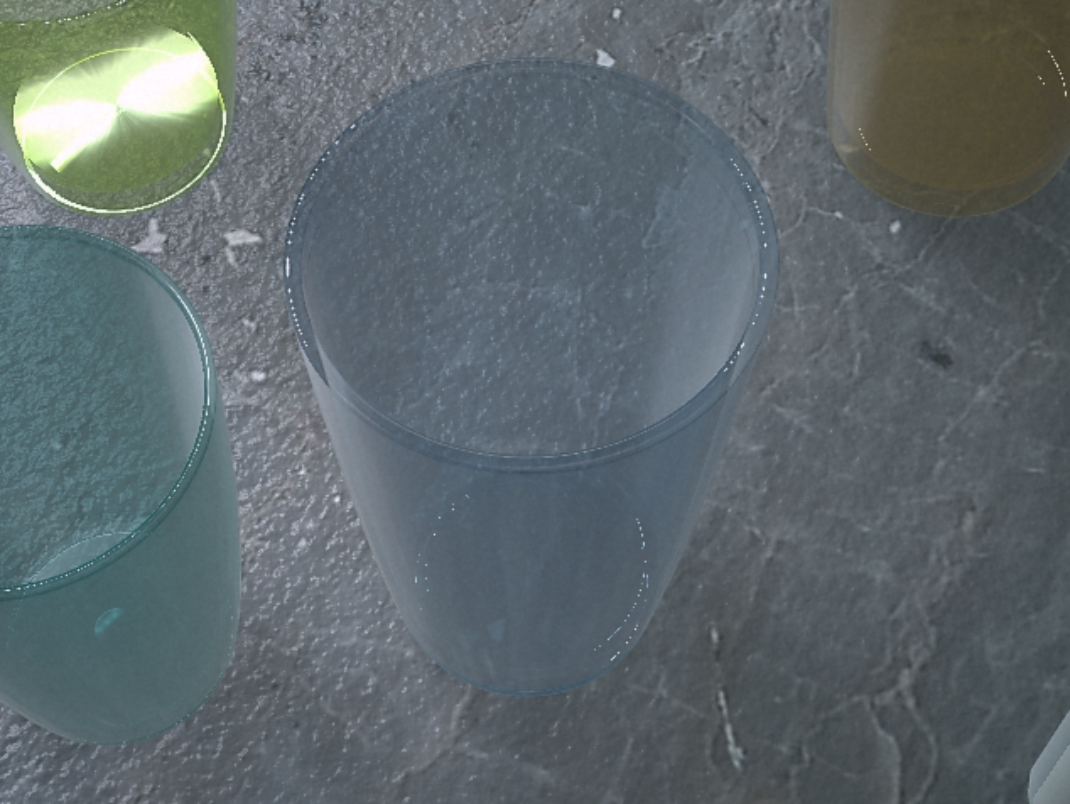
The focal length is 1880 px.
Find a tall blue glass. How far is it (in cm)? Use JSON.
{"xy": [507, 460], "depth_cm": 30.4}
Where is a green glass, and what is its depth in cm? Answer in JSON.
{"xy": [64, 34], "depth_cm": 42.3}
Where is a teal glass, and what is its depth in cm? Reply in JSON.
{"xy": [68, 362], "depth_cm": 40.6}
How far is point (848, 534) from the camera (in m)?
0.442
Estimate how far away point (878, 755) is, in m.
0.417
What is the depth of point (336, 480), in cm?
46.4
